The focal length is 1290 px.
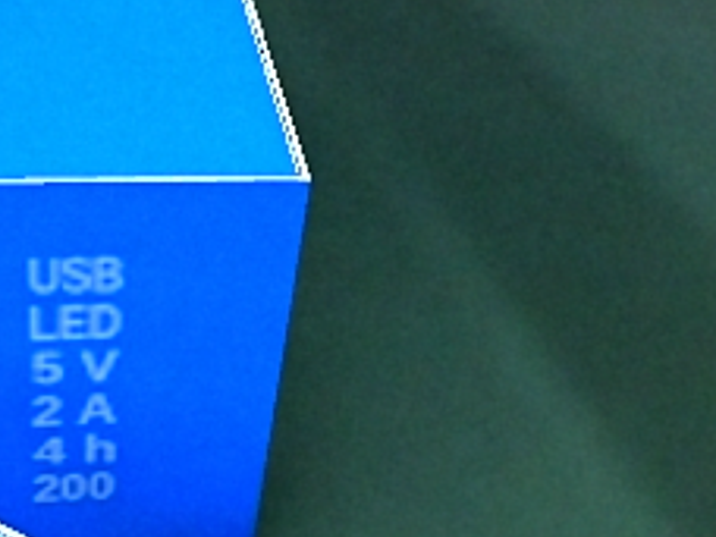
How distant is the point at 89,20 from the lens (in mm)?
275

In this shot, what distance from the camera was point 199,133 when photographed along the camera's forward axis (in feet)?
0.81

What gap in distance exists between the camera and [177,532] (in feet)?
0.98

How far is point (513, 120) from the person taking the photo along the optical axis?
0.49m

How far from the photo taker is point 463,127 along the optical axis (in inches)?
18.80

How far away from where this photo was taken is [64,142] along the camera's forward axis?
238 mm

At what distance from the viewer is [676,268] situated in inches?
16.88

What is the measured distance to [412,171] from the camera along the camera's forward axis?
0.45 m
